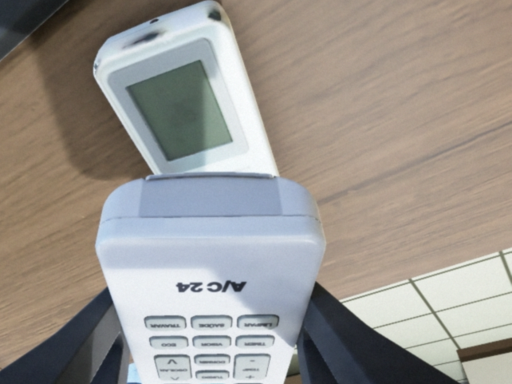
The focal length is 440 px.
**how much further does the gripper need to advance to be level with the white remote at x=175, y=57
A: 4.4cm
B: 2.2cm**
A: 4.4cm

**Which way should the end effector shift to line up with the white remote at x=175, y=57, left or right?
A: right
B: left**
B: left

